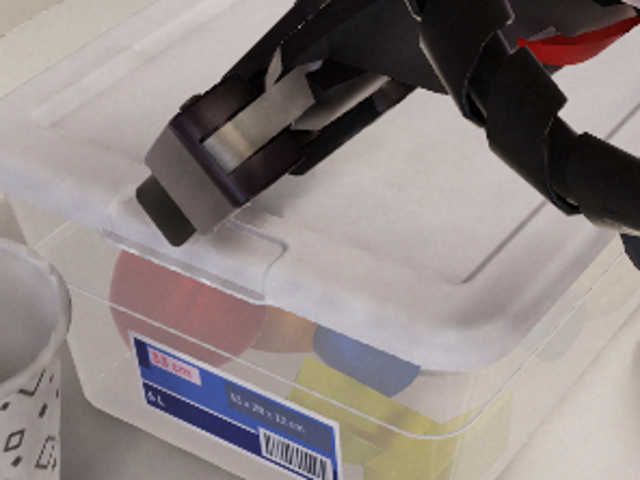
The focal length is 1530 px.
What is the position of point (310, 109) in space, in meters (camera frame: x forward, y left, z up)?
(0.363, 0.002, 0.031)

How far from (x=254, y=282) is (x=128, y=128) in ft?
0.30

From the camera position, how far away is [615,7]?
1.076 feet

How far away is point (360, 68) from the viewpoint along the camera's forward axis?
354 millimetres

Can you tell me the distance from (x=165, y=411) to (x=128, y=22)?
0.467 ft

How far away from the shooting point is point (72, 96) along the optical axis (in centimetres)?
52.5

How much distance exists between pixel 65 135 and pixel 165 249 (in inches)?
2.49

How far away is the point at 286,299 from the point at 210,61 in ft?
0.44

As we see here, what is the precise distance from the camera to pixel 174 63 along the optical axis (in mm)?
548

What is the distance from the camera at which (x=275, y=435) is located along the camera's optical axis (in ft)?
1.68

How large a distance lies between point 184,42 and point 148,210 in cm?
12.5

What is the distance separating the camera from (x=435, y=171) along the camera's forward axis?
0.49 metres

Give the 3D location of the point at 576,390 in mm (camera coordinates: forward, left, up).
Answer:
(586, -99, -58)

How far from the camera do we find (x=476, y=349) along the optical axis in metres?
0.42

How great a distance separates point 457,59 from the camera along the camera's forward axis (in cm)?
20.8

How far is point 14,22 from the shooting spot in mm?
821

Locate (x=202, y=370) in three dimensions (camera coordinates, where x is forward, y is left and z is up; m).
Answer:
(0.514, 0.040, -0.044)
